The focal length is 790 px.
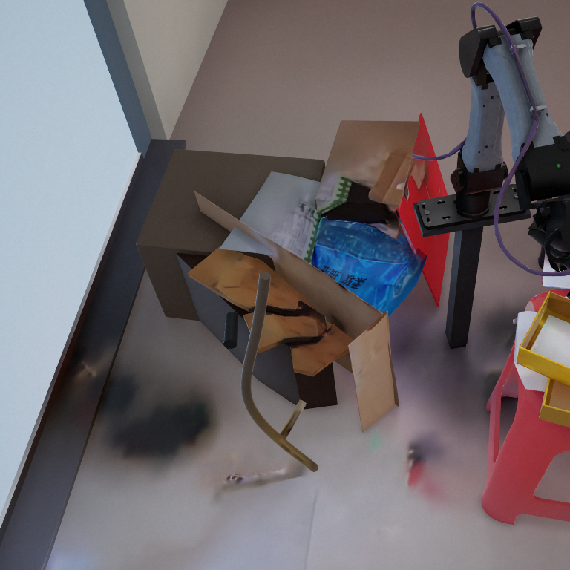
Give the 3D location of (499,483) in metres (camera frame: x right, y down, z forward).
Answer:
(0.422, 0.391, 1.562)

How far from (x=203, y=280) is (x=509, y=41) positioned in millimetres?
849

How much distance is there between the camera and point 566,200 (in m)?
1.007

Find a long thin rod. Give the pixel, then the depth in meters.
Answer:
[245,383], 1.503 meters

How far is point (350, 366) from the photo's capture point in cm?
187.1

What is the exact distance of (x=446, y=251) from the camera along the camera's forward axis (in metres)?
2.055

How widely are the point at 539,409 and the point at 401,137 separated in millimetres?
769

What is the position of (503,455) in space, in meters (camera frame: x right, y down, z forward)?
(0.416, 0.324, 1.508)

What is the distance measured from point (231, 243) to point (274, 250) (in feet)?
0.329

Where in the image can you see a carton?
(375,160)

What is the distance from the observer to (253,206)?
70.99 inches

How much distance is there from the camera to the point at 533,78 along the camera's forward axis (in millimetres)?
1114

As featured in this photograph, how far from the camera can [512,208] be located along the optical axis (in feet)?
4.963

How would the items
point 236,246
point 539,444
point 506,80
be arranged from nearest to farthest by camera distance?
point 506,80 < point 539,444 < point 236,246

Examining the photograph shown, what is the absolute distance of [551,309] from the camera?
1314 mm

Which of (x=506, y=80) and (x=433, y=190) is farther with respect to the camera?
(x=433, y=190)

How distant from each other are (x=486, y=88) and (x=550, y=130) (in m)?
0.192

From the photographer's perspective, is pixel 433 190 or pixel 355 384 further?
pixel 433 190

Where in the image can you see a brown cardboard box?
(368, 382)

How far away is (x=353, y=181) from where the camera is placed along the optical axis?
180.0 cm
